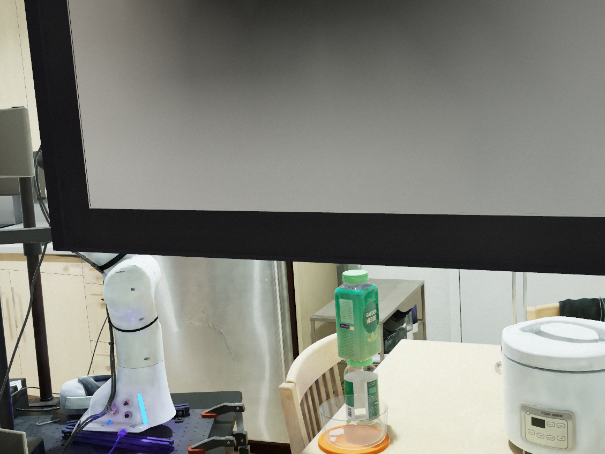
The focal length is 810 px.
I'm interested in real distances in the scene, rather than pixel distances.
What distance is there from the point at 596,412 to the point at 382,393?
0.614 meters

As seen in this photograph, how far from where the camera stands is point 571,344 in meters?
1.653

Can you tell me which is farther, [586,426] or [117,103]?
[586,426]

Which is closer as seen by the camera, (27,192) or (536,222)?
(536,222)

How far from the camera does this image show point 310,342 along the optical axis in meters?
3.491

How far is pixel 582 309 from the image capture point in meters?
2.381

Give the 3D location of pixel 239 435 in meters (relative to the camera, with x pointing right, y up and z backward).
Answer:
(-0.159, -0.523, -2.043)

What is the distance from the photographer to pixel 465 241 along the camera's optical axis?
712 mm

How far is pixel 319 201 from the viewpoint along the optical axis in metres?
0.749

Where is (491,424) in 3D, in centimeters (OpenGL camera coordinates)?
(42.6, -44.5, -184.3)

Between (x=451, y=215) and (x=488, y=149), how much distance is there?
6.9 centimetres

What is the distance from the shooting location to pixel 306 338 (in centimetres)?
345.7

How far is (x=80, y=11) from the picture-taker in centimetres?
81.6

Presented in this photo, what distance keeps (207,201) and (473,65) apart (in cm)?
28.6

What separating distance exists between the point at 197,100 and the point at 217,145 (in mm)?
48

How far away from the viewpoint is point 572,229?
26.56 inches

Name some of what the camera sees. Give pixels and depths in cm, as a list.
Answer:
- glass bowl [350, 413]: 185.7 cm
- white rice cooker [591, 387]: 156.9 cm
- green container [355, 318]: 182.1 cm

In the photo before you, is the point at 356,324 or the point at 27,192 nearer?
the point at 356,324
